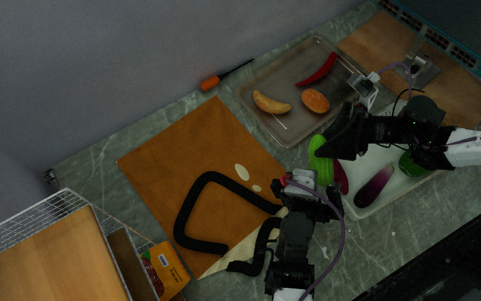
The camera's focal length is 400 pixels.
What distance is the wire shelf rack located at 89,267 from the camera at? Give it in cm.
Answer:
58.3
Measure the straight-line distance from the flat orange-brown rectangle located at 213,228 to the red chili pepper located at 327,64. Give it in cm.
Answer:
57.5
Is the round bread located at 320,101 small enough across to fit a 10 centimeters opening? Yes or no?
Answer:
yes
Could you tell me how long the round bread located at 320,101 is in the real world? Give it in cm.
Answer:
8.5
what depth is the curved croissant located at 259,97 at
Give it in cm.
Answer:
113.0
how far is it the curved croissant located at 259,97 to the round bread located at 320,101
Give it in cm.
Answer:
17.1
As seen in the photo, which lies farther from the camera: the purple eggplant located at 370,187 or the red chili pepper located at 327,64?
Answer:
red chili pepper
